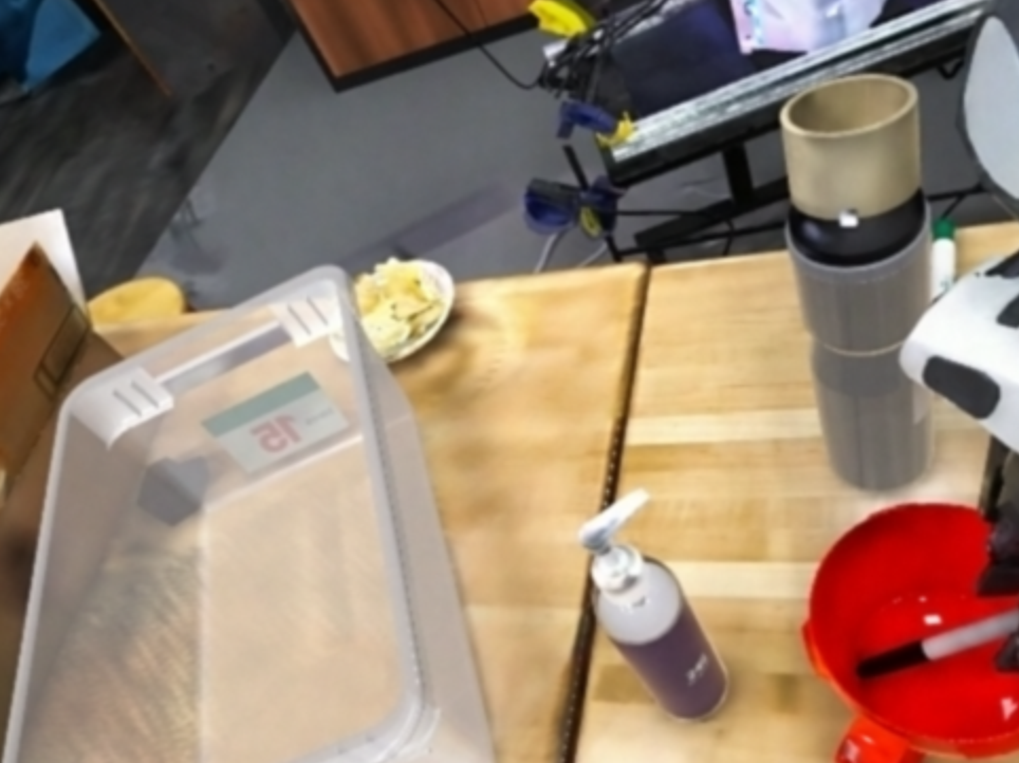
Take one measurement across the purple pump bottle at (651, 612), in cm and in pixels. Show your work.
Real size: about 4.7 cm
Opposite edges: (604, 633), (686, 597)
Size in pixels = sqrt((686 - 604)^2 + (633 - 597)^2) = 90 px
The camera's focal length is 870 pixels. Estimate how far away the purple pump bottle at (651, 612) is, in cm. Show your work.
Distance = focal length * real size / size in pixels = 870 * 4.7 / 90 = 45.4 cm
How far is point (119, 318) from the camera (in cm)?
170.1
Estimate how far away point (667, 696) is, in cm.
51.6
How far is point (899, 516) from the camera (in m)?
0.51
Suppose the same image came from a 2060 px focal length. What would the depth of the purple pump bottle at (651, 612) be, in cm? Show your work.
Distance = focal length * real size / size in pixels = 2060 * 4.7 / 90 = 107.6 cm
